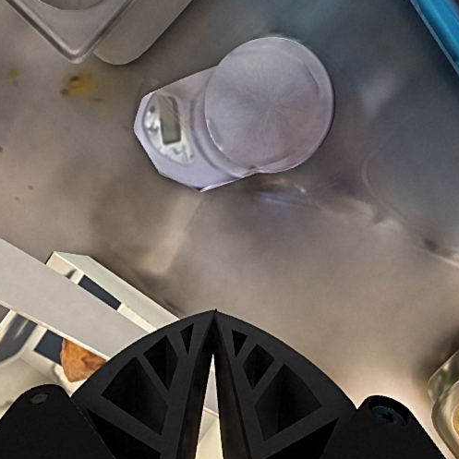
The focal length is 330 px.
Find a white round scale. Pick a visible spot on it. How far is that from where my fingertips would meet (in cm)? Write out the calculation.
Where the fingertips would meet: at (213, 341), depth: about 11.7 cm
White round scale: at (238, 103), depth: about 24.4 cm
Ahead = object depth - fingertip depth = 24.4 - 11.7 = 12.7 cm
Right of the fingertips: about 1.8 cm
Down from the fingertips: about -13.8 cm
Distance = sqrt(ahead^2 + right^2 + down^2) = sqrt(12.7^2 + 1.8^2 + (-13.8)^2) = 18.8 cm
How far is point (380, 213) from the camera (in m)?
0.281
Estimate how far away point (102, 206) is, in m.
0.280
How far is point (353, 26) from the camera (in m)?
0.271
